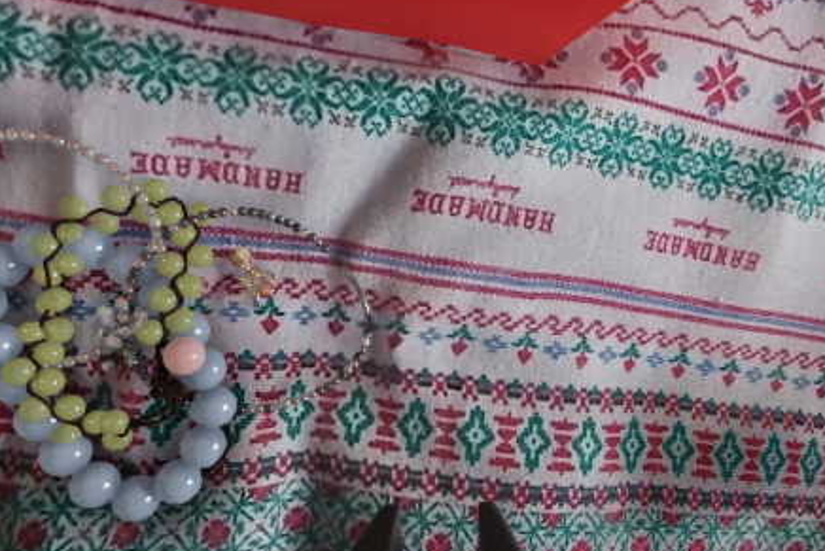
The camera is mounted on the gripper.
Operator: how far in front of the tool tip is the light blue bead bracelet seen at <186, 483>, along the approach
Robot: 4.3 cm.
Operator: what move, relative to the hand itself, reaches the small gold stud earring
Robot: Left 5.5 cm / up 2.9 cm / forward 6.9 cm.
Operator: How far left or right, up or down, and forward or back must the fingertips move to reach the white pearl bracelet seen at <133, 188>?
Robot: Left 7.7 cm / up 4.8 cm / forward 6.5 cm.
Operator: Is the thin beaded bracelet seen at <110, 326> still farther away than 12 cm along the line the tool tip is pointing? (Y/N)
Robot: N.
